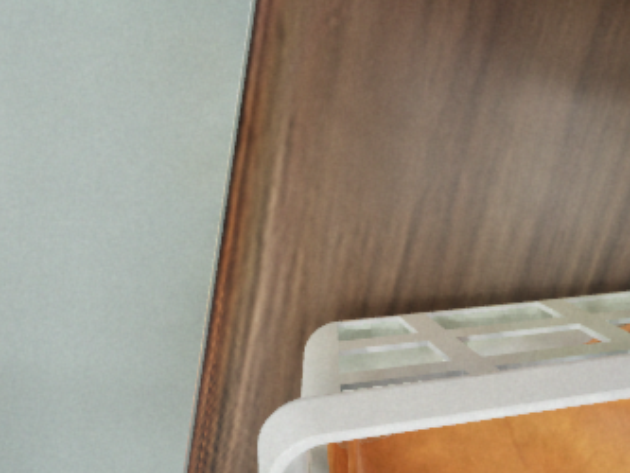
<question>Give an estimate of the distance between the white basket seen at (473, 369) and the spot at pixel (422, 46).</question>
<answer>79 mm</answer>
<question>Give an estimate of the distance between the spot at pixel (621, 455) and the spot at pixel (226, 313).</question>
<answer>96 mm</answer>
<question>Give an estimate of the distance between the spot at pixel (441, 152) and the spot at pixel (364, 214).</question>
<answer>23 mm</answer>
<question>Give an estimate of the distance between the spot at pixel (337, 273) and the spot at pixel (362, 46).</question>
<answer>55 mm</answer>
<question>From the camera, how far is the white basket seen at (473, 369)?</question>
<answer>171 mm</answer>
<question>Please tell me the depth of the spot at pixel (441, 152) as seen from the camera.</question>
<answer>228 mm</answer>
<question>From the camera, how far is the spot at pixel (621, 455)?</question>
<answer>209 mm</answer>
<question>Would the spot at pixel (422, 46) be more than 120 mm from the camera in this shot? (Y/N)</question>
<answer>Y</answer>
